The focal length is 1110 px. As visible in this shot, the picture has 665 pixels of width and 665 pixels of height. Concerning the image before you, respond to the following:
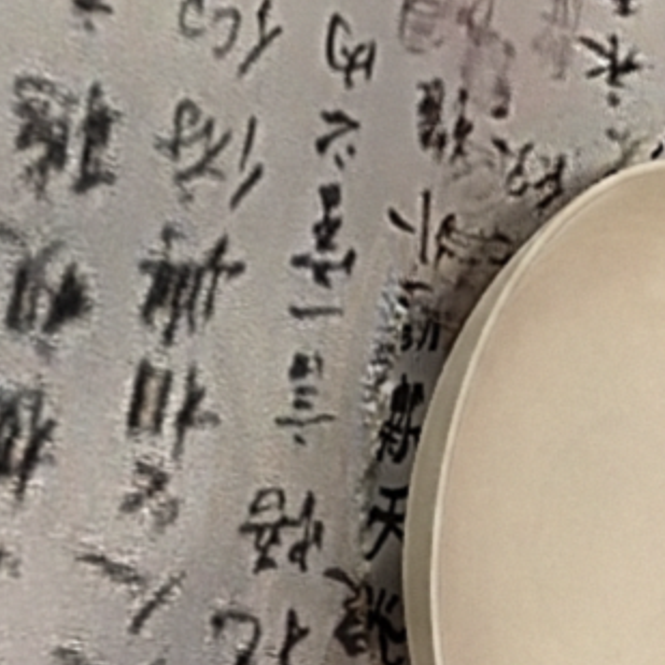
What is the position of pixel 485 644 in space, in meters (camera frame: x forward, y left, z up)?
(0.279, -0.038, -0.078)

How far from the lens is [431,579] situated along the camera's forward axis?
0.233 m

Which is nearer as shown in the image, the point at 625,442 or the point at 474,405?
the point at 474,405

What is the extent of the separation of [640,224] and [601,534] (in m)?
0.082

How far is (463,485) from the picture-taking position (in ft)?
0.908

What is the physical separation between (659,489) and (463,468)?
0.082 meters

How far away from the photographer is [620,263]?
31.9 cm

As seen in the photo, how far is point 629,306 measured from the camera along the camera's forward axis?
325mm

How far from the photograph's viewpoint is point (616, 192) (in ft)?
0.945

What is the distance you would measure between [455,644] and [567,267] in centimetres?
10.0

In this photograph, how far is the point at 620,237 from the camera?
0.314 metres

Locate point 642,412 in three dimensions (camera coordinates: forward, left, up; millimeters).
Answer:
(328, -85, -24)

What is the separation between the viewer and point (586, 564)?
1.012 ft

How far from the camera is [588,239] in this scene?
0.304m

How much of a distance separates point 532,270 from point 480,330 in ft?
0.151

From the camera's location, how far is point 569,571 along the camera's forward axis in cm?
30.3

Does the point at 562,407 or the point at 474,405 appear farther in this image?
the point at 562,407

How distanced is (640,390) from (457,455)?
0.249 ft

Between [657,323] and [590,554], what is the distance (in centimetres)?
6.9

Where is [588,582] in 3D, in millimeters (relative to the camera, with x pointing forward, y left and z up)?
(309, -69, -68)
